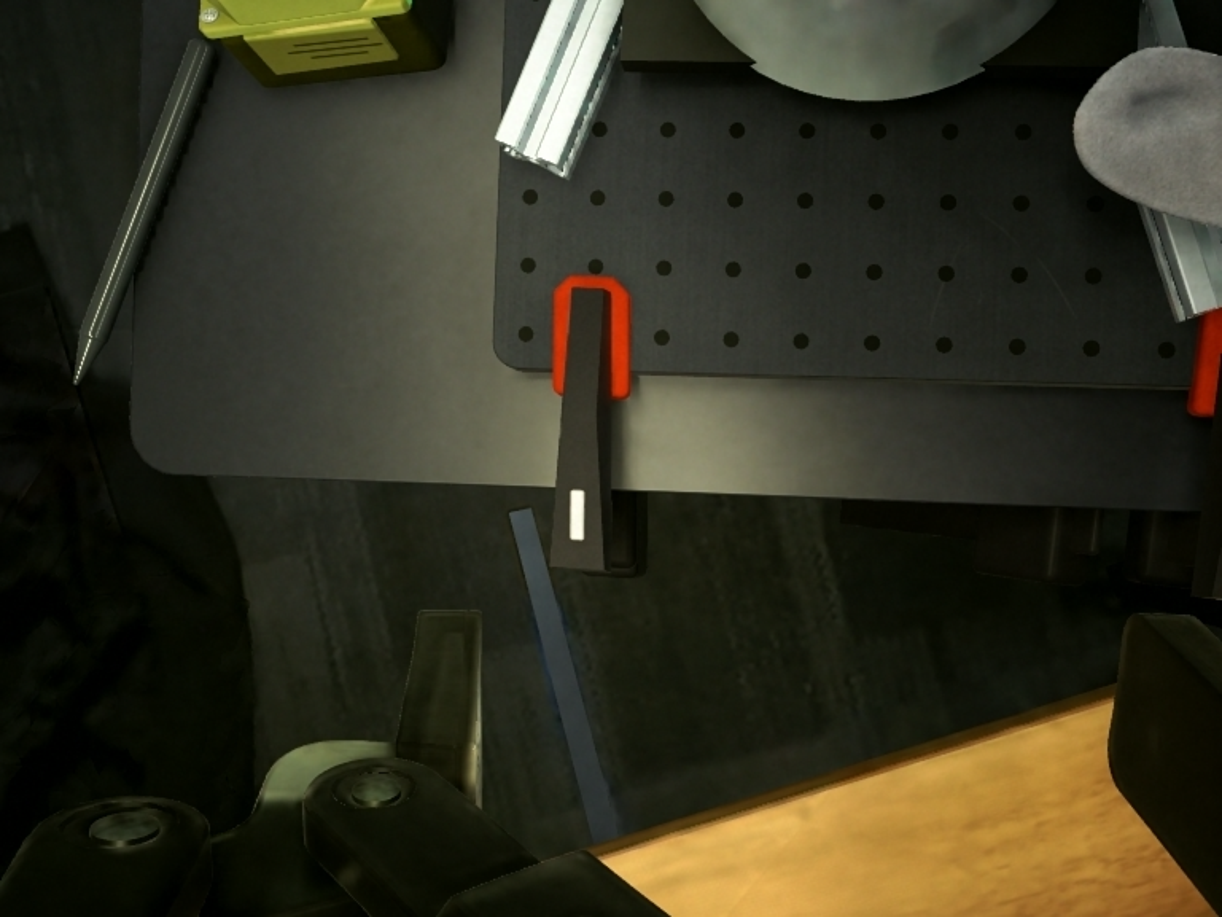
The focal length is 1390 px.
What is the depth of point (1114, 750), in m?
0.164
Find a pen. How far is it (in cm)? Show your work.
Location: (191, 93)
Endpoints: (75, 385), (205, 41)
Span in pixels = √((205 − 75)² + (385 − 41)²) = 368 px
Actual span ≈ 14.3 cm
Depth = focal length × actual span ÷ span in pixels = 1390 × 14.3 ÷ 368 = 54.0 cm
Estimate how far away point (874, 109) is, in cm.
50.3
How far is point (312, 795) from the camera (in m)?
0.112
